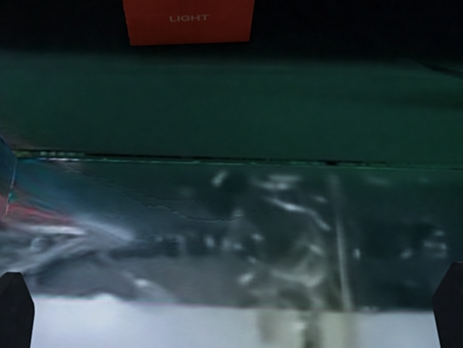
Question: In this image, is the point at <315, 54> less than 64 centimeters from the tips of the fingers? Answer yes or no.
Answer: yes

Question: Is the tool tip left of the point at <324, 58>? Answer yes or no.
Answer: yes

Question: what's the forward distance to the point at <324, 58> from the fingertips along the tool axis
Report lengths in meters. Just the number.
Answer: 0.285

